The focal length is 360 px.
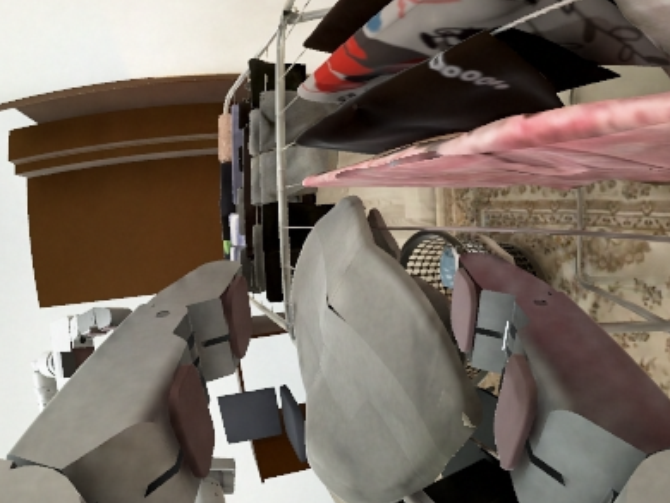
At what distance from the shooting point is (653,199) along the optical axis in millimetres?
563

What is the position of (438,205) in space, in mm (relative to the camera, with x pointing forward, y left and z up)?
(1339, -401, 181)

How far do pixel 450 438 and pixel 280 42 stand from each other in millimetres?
590

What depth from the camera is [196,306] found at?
117 mm

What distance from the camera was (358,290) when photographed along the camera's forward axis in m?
0.23

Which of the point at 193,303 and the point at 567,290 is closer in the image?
the point at 193,303

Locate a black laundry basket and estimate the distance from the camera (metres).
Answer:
(461, 248), 0.782 metres

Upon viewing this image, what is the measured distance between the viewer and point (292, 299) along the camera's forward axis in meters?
0.38

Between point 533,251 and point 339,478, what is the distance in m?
0.92

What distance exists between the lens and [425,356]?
18.7 centimetres

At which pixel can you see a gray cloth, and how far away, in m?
[353,304], 0.232 m

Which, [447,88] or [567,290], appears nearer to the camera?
[447,88]

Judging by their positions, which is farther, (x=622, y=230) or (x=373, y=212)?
(x=622, y=230)

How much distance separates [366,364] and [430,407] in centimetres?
6.0

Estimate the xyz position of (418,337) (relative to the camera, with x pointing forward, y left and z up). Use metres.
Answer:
(0.195, -0.047, -0.048)

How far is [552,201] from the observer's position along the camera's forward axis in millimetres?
846

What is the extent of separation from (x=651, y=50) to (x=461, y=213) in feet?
3.43

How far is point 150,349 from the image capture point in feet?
0.28

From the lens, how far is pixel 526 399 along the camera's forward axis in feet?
0.22

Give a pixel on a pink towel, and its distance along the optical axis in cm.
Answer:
[584,134], 13.1 cm
